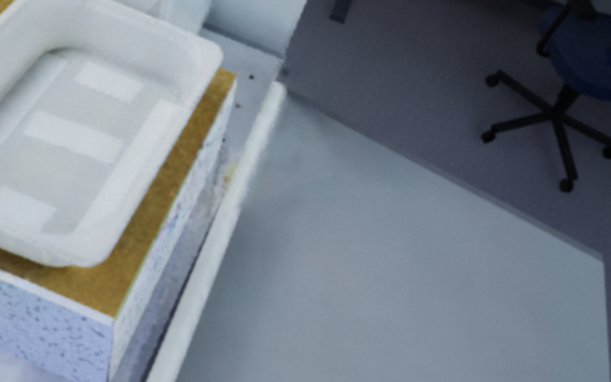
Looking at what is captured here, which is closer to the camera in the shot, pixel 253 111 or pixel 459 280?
pixel 459 280

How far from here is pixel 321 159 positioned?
4.221 feet

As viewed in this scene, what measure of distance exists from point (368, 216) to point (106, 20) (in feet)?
1.908

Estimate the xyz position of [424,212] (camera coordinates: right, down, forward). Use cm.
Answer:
(23.5, 4.3, 127.4)

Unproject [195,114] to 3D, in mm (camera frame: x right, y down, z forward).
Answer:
(-170, -118, 993)

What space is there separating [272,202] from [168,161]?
0.304 meters

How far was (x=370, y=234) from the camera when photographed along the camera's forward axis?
120.8 centimetres

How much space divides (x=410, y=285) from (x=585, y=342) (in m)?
0.344

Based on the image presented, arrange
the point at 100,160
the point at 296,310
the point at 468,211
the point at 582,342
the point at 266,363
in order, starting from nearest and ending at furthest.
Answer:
the point at 100,160 → the point at 266,363 → the point at 296,310 → the point at 582,342 → the point at 468,211

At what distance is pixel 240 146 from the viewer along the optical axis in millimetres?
1245

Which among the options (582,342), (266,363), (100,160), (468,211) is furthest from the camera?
(468,211)

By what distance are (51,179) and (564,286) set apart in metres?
0.953

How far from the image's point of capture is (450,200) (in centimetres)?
131.3

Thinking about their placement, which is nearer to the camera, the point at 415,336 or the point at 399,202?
the point at 415,336

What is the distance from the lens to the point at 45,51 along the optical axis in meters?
0.982

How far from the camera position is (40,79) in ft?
3.118

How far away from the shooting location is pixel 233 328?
1024mm

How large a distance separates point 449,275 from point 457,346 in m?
0.141

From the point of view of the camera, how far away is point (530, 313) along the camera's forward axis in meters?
1.196

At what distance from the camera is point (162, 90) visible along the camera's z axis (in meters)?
1.001

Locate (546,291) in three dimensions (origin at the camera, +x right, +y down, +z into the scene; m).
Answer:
(0.462, 0.192, 1.238)

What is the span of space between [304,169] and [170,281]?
1.188 feet

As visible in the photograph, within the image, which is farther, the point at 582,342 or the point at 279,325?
the point at 582,342
